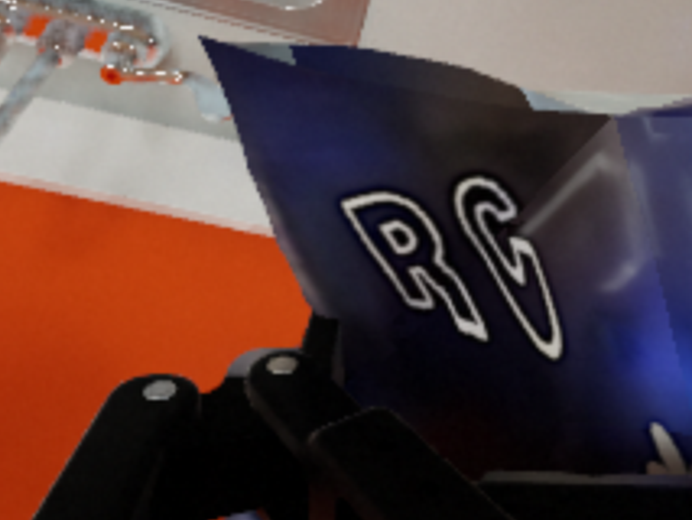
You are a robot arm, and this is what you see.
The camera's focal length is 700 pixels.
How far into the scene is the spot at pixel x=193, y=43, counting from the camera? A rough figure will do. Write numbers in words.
Sixty centimetres
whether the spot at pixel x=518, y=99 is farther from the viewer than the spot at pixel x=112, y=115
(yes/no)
No
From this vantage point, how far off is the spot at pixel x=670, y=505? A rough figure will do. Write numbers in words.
Nine centimetres
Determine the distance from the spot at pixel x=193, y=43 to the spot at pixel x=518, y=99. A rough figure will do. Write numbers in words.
Fifty-four centimetres
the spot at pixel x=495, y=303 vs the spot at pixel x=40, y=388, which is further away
The spot at pixel x=40, y=388
